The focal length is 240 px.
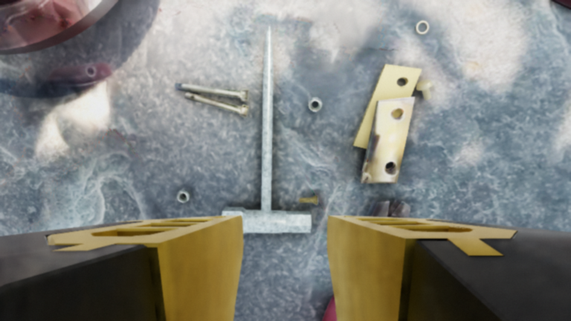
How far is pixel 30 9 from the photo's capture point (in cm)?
13.9

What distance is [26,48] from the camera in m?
0.14

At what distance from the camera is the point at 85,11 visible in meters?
0.14

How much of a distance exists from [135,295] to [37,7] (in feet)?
0.65

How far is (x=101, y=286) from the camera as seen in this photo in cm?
2.1

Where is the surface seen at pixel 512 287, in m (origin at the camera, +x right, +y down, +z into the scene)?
(0.019, 0.011, 0.020)

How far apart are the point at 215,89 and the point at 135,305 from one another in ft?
0.58

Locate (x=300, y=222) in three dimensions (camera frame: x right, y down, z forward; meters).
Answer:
(0.012, 0.047, 0.185)

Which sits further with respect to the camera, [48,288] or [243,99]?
[243,99]

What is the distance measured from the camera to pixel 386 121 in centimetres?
18.1

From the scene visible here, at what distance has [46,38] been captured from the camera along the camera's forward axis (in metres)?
0.14

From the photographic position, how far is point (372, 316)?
0.128 feet

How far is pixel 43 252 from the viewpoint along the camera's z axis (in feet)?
0.07

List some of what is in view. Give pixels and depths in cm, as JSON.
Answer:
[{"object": "yellow metal plate", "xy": [385, 79], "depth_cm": 18.0}]

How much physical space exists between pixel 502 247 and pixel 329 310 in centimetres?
21.3

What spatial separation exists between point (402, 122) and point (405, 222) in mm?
146

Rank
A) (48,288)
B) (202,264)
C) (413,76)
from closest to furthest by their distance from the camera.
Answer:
(48,288), (202,264), (413,76)

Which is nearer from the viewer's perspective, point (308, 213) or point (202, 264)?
point (202, 264)
